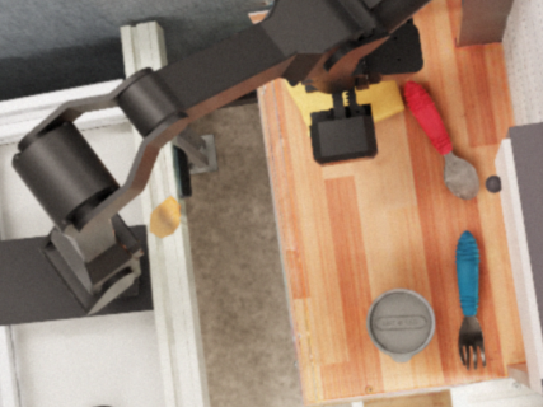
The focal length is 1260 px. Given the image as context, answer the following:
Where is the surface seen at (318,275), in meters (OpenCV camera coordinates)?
(0.048, 0.074, 1.297)

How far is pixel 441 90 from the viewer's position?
1.300m

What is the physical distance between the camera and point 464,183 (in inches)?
50.20

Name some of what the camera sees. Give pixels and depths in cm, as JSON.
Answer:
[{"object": "blue handled fork", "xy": [464, 269], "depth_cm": 126.2}, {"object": "red handled spoon", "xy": [463, 182], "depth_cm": 127.5}]

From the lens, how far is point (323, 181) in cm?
130.6

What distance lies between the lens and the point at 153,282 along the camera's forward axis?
1316 mm

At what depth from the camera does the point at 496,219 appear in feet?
4.198

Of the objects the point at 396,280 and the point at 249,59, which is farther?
the point at 396,280

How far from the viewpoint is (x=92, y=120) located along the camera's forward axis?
4.405 feet

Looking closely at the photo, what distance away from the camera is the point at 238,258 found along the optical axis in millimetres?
1840

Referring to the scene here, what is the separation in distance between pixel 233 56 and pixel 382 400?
1.720 ft

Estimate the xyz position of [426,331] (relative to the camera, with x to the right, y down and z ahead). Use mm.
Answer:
(151, 124, 1227)

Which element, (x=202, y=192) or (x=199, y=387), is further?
(x=202, y=192)

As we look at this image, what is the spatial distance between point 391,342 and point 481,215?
0.165 metres

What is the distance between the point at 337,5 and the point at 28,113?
467 mm

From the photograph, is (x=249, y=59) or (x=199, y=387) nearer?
(x=249, y=59)

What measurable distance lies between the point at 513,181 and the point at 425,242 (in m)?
0.413

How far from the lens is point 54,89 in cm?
163.6
